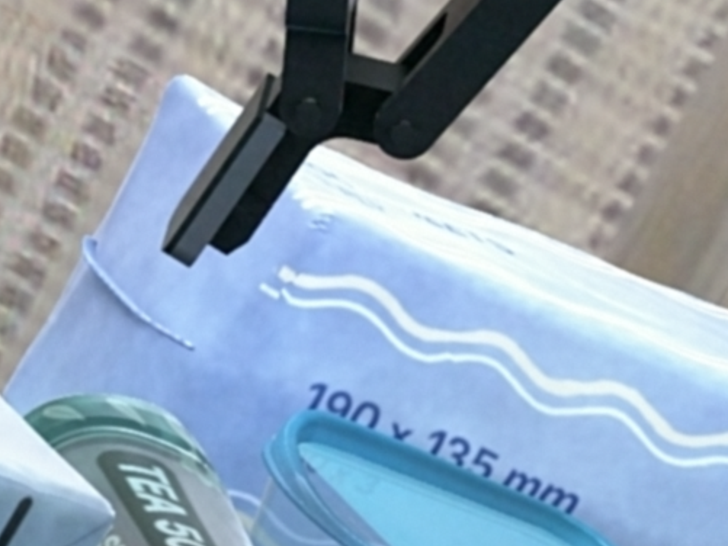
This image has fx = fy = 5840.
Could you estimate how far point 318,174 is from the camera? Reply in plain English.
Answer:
Along the camera's viewing axis, point 318,174 is 1.53 meters out.
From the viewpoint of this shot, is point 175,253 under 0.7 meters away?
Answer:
Nope.
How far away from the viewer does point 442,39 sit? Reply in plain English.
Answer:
The estimated depth of point 442,39 from the camera is 1.14 meters.
